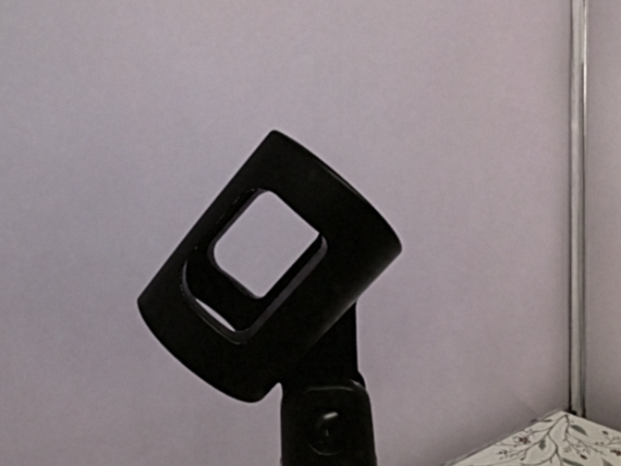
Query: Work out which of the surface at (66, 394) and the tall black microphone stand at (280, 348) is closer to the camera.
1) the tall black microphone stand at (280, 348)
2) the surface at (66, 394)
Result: 1)
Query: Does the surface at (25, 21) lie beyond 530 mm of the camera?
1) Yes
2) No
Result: 2)
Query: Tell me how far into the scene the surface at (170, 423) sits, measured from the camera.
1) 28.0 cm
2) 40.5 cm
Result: 2)
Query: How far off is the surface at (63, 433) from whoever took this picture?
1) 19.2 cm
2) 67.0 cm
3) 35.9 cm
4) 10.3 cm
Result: 3)
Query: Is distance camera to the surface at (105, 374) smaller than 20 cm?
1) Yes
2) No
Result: 2)
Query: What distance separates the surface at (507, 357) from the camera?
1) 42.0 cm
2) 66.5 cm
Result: 2)
